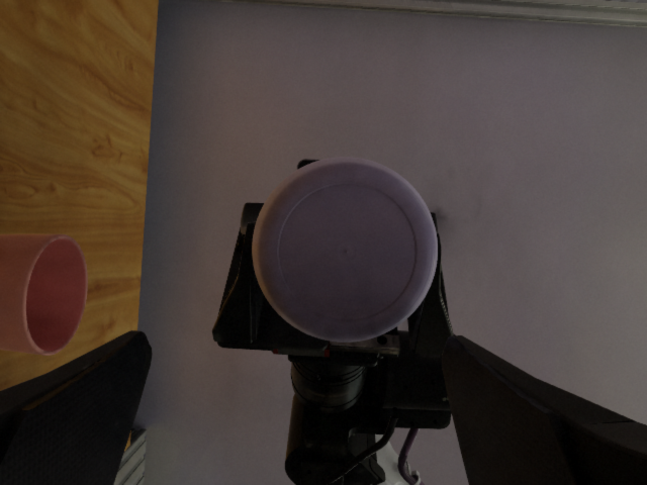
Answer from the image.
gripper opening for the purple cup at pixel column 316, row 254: 55 mm
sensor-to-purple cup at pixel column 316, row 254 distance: 149 mm
